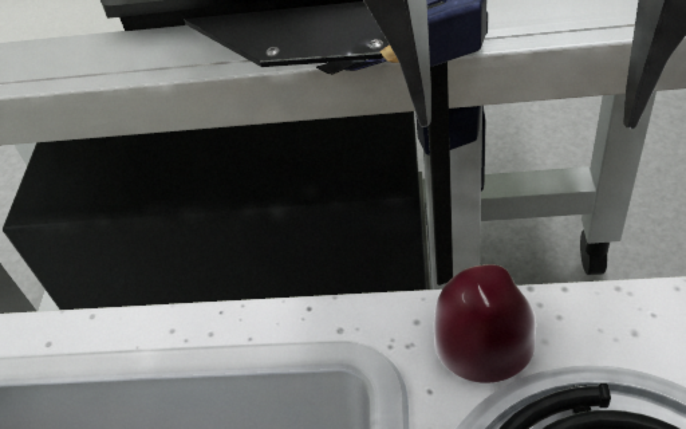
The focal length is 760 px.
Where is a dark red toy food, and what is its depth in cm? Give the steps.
Pixel: (469, 311)
Opposite edges: (485, 264), (485, 383)
Apparent size = 383 − 264 = 119 px
True size ≈ 4.9 cm
Distance from the camera = focal length × true size / apparent size = 760 × 4.9 / 119 = 31.3 cm
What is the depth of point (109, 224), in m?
0.601
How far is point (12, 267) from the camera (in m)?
1.124
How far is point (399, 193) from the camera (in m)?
0.580
